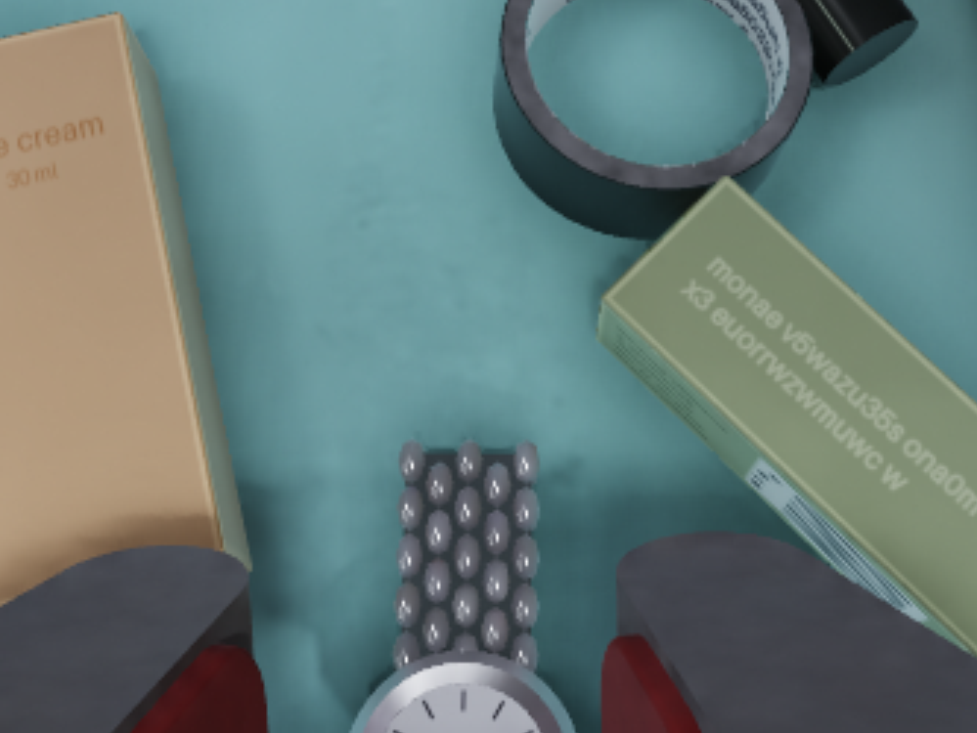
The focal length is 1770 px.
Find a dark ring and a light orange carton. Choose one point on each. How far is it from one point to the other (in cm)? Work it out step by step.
Dark ring: pixel (784, 33), depth ≈ 22.1 cm
Light orange carton: pixel (48, 200), depth ≈ 20.7 cm
Offset across the image ≈ 9.0 cm
Depth offset = 22.1 − 20.7 = 1.4 cm
Distance = √(offset across the image² + depth offset²) = √(9.0² + 1.4²) = 9.1 cm
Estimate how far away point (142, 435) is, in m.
0.199
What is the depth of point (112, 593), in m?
0.165
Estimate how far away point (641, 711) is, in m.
0.149
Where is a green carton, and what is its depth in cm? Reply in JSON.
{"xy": [729, 318], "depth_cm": 20.1}
